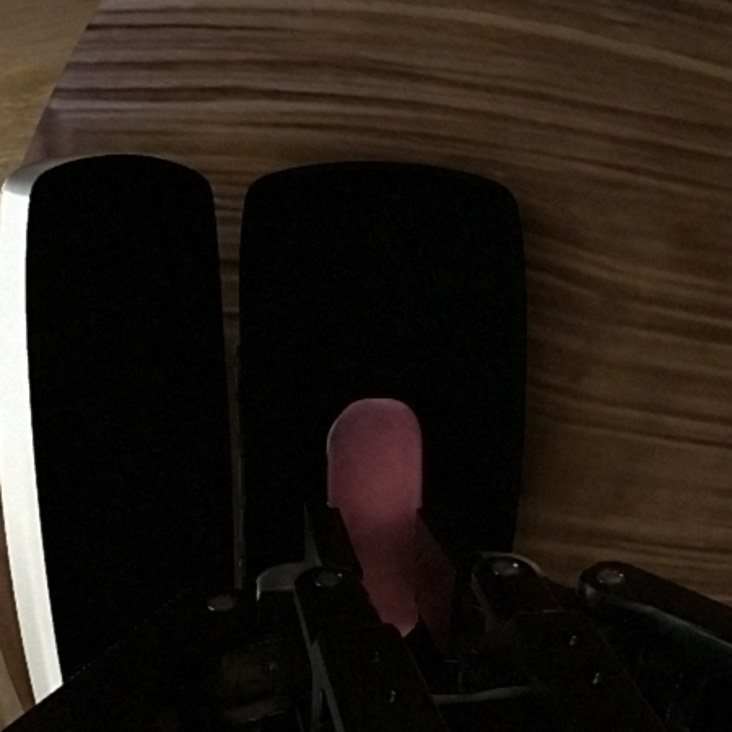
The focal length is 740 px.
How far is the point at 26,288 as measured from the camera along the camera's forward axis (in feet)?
0.33

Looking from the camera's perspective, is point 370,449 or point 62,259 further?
point 370,449

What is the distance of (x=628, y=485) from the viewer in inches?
7.25

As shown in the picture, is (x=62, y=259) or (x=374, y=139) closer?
(x=62, y=259)

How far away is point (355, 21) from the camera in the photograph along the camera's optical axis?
167 millimetres

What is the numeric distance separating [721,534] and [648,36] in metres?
0.13

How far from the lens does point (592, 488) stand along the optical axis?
18.5 centimetres

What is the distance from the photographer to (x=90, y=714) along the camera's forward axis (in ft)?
0.26

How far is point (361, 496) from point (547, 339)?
6.1cm

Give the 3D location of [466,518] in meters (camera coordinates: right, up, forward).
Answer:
(0.026, -0.038, 0.184)

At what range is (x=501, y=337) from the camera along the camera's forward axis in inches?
6.68

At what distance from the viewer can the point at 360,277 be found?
173 mm

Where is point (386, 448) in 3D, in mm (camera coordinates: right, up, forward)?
(4, -18, 159)

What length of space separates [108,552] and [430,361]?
0.09 meters

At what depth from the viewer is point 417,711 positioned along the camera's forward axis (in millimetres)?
79

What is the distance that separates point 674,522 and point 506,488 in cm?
5.3

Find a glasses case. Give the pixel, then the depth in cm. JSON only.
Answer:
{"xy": [127, 519], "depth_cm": 15.1}
